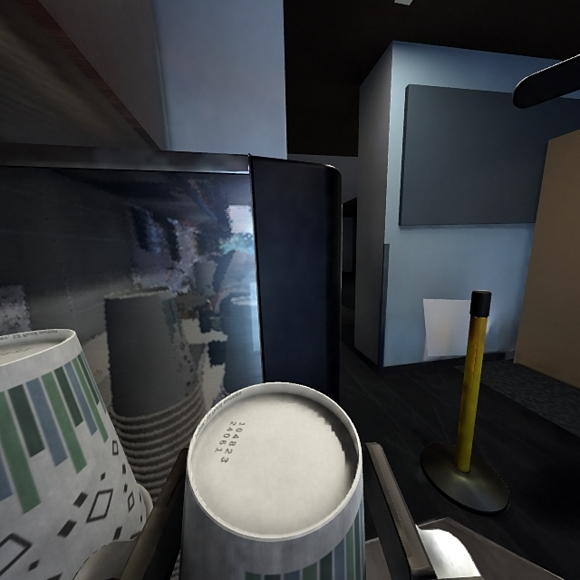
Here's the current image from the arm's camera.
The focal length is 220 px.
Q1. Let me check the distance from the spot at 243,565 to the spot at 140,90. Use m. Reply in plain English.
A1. The segment joining the spot at 243,565 and the spot at 140,90 has a length of 0.607 m.

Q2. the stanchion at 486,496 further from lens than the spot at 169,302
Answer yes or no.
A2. yes

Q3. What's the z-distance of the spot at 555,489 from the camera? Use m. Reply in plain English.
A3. The camera depth at the spot at 555,489 is 1.116 m.

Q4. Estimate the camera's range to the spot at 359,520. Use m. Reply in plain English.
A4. Seen from the camera, the spot at 359,520 lies at a depth of 0.063 m.

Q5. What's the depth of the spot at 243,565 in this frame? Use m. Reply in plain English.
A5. The spot at 243,565 is at a depth of 0.050 m.

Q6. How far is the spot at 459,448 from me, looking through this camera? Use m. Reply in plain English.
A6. The image puts the spot at 459,448 at a depth of 1.155 m.

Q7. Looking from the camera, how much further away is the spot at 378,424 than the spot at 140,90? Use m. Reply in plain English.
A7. The additional distance from the camera to the spot at 378,424, beyond the spot at 140,90, is 1.164 m.

